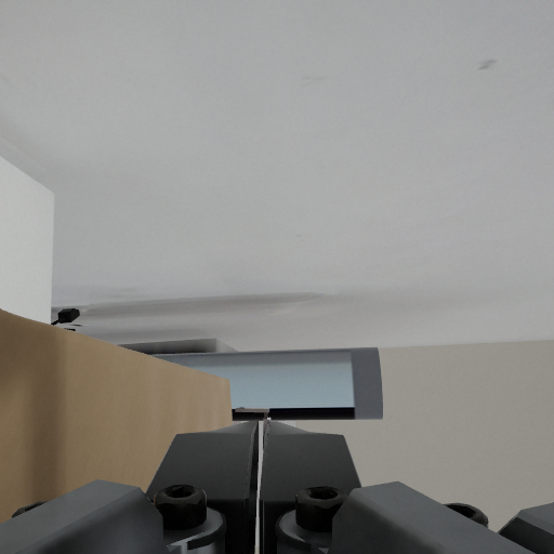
**Question:** Can you measure the surface at 61,430 to the surface at 224,530 (inches)? Round it. Reply in plain English.
**Answer:** In the real scene, the surface at 61,430 and the surface at 224,530 are separated by 3 inches, point to point.

**Question:** Find the distance between the surface at 220,484 and the camera. (in inches) Round it. Reply in plain English.
**Answer:** The distance from the camera to the surface at 220,484 is 3 inches.

**Question:** Is the surface at 5,342 more than 2.2 inches from where the picture was taken? True or false?
**Answer:** True

**Question:** Given the surface at 61,430 and the surface at 113,354, return the one farther from the camera. Reply in plain English.
**Answer:** Of the pair the surface at 61,430 and the surface at 113,354, the one farther out is the surface at 113,354.

**Question:** Depth to the surface at 273,462, please. (in inches) Round it. Reply in plain English.
**Answer:** Relative to the camera, the surface at 273,462 sits at a depth of 3 inches.

**Question:** The surface at 29,461 and the surface at 224,530: which of them is farther from the lens? Reply in plain English.
**Answer:** From the camera's viewpoint, the farther of the surface at 29,461 and the surface at 224,530 is the surface at 29,461.

**Question:** Let me check the distance from the surface at 113,354 to the surface at 29,461. (in inches) Round it. Reply in plain English.
**Answer:** The surface at 113,354 and the surface at 29,461 sit about 2 inches from each other.

